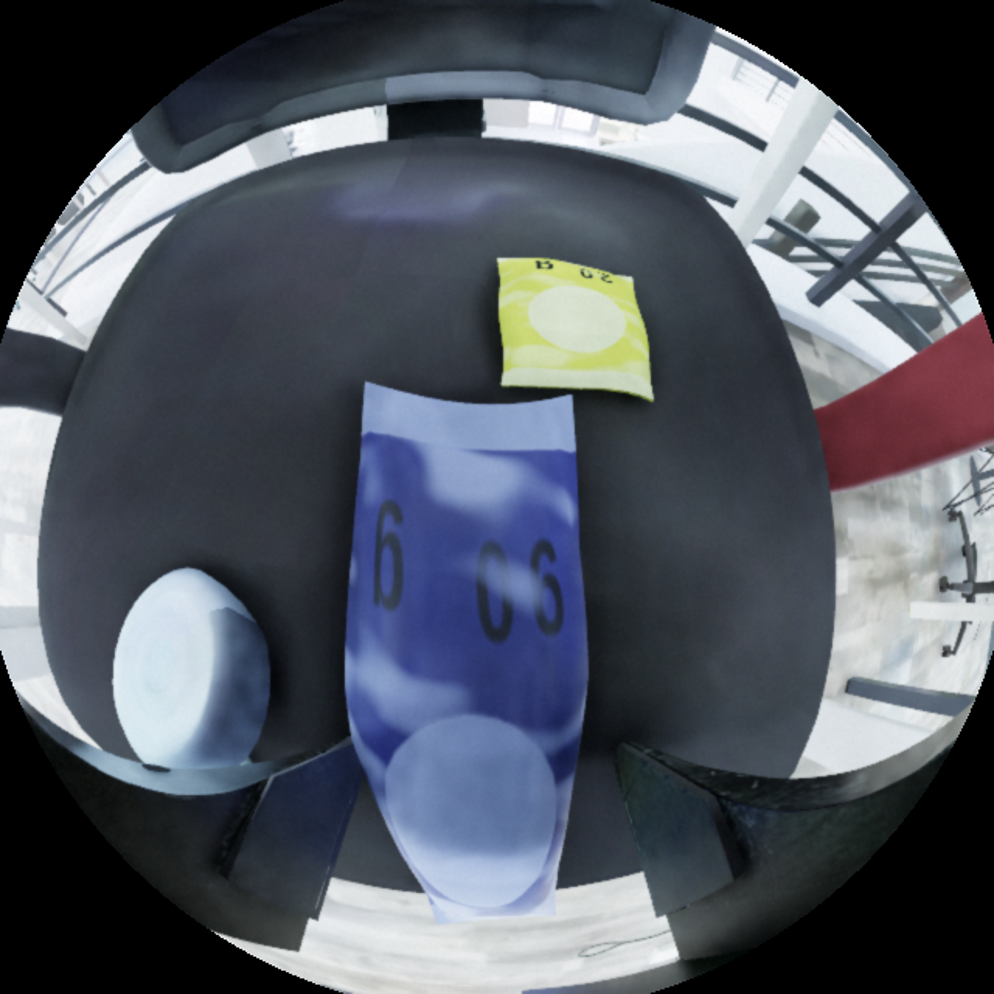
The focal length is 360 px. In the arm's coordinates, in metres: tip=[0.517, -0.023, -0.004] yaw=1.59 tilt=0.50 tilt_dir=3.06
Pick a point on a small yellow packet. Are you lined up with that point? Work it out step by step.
Small yellow packet: pixel (590, 306)
Going straight down, the gripper lands at: (485, 739)
Gap right in the picture ≈ 0.041 m
Gap up in the picture ≈ 0.157 m
Picture right, in the arm's axes = (cos(yaw), sin(yaw)) = (cos(1.59), sin(1.59)) = (-0.019, 1.000)
Picture up, in the arm's axes = (-sin(yaw), cos(yaw)) = (-1.000, -0.019)
Move = gap right × picture right + gap up × picture up = 0.041 × (-0.019, 1.000) + 0.157 × (-1.000, -0.019) = (-0.158, 0.038) m
Goal = tip + move = (0.517, -0.023) + (-0.158, 0.038) = (0.359, 0.015) m
Length of the move = √((-0.158)² + 0.038²) = 0.163 m
Lined up (within 0.02 m)? 0.163 ≥ 0.02, so no
